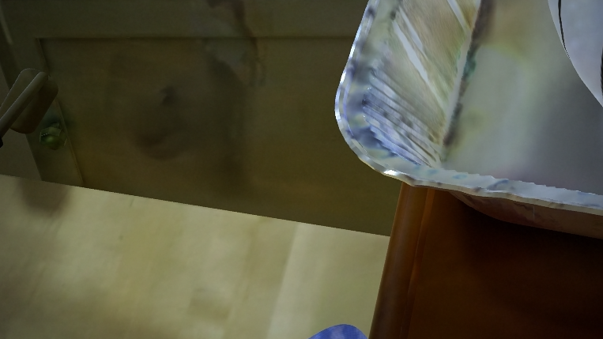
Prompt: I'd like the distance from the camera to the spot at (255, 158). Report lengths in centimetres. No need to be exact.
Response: approx. 109 centimetres

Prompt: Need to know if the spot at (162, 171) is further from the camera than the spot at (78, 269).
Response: yes

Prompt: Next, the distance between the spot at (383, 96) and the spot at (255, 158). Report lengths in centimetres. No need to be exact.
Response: approx. 73 centimetres

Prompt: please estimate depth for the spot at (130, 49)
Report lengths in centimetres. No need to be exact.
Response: approx. 97 centimetres

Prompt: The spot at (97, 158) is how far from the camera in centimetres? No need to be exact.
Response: approx. 109 centimetres

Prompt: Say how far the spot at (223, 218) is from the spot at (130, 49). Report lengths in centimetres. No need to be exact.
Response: approx. 43 centimetres

